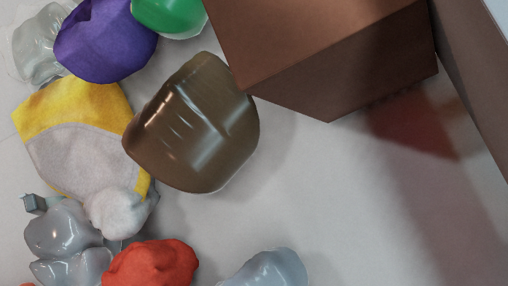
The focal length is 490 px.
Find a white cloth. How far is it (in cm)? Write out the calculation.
Pixel: (123, 218)
Edge pixels: (116, 185), (132, 235)
Apparent span = √((132 - 116)² + (235 - 185)²) = 52 px
True span ≈ 5.7 cm
Depth = focal length × true span / apparent span = 490 × 5.7 / 52 = 53.7 cm
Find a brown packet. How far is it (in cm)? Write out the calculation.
Pixel: (196, 105)
Edge pixels: (157, 91), (241, 167)
Apparent span = √((241 - 157)² + (167 - 91)²) = 113 px
True span ≈ 11.3 cm
Depth = focal length × true span / apparent span = 490 × 11.3 / 113 = 49.0 cm
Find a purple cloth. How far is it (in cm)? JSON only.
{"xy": [120, 44], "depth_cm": 51.4}
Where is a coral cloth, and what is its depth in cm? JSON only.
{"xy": [172, 262], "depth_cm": 50.9}
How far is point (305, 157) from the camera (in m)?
0.515
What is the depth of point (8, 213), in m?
0.678
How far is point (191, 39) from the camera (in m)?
0.593
